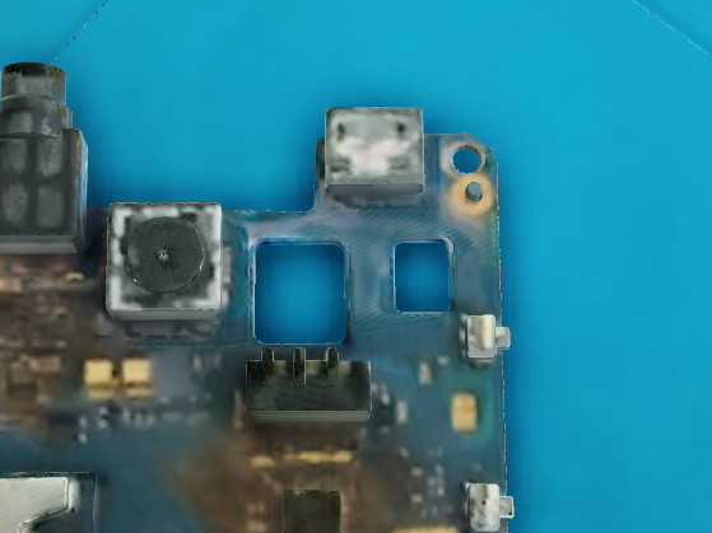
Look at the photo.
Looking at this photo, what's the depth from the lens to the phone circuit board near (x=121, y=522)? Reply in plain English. It's about 116 mm away.
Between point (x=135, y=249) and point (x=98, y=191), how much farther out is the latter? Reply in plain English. 23 mm farther.
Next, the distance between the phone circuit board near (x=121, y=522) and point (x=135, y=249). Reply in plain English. 21 mm or so.
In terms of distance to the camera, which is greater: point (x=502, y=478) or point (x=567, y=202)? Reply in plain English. Point (x=567, y=202).
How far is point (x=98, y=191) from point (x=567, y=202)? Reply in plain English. Around 44 mm.
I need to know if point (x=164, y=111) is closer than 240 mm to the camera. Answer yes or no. Yes
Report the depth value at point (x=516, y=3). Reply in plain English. Close to 148 mm.
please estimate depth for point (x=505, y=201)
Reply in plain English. 143 mm from the camera.
